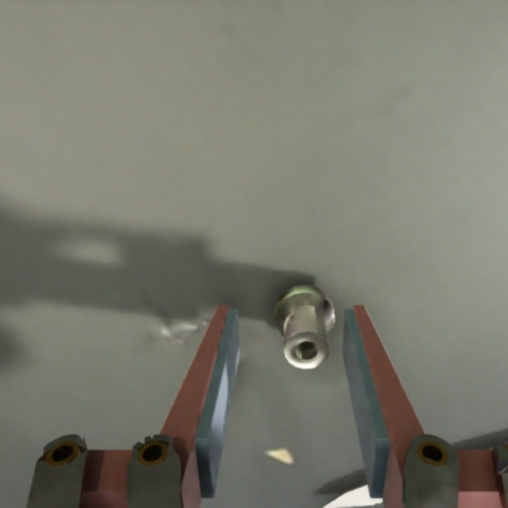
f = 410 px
Is the separation between the spot at (89, 33) and the tool tip below 51 mm? Reply YES or NO. -> NO
Find the distance between the spot at (378, 286) and the camera. Measure in millimetres. -> 166 mm
What side-to-side motion aligns the claw with the spot at (378, 286) in millimetres? -> 35 mm to the right
How far above or below the gripper's pointing line is the spot at (378, 286) in the wrist camera image in millimetres? -> 8 mm up
